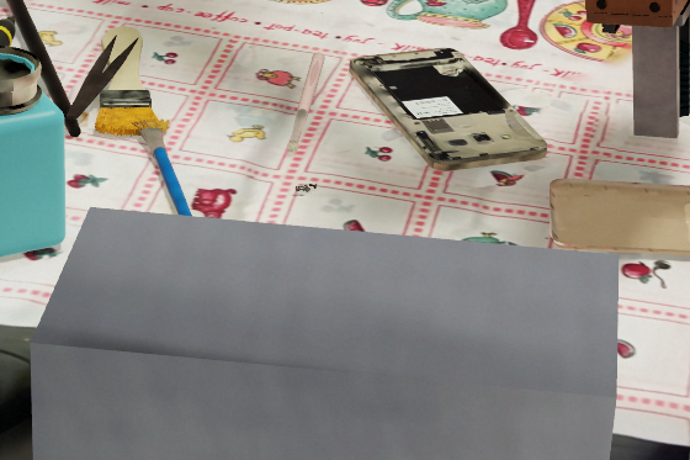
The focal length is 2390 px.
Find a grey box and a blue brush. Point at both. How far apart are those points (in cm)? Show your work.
Grey box: pixel (452, 370), depth ≈ 95.9 cm
Blue brush: pixel (155, 139), depth ≈ 131.6 cm
Gap across the image ≈ 19.4 cm
Depth gap = 131.6 − 95.9 = 35.7 cm
Total distance = √(gap across the image² + depth gap²) = √(19.4² + 35.7²) = 40.6 cm
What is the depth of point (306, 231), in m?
1.055
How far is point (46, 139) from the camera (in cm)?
118.3
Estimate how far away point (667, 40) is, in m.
1.235
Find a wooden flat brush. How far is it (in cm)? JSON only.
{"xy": [115, 102], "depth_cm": 135.5}
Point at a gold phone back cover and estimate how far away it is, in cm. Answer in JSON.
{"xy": [663, 216], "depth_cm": 128.4}
